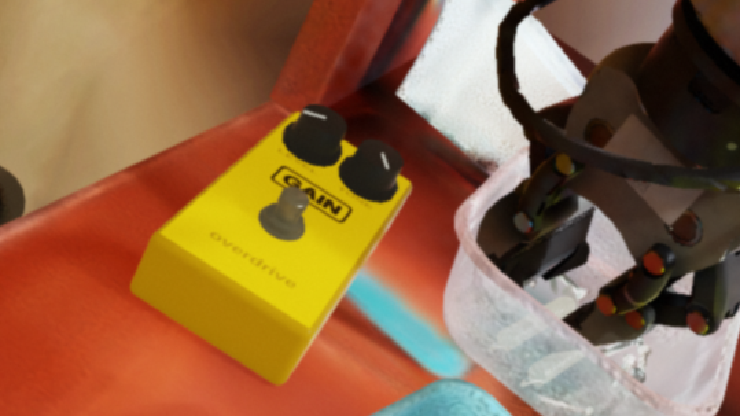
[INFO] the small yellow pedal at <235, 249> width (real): 5.9 cm
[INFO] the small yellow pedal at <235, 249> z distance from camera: 28.7 cm
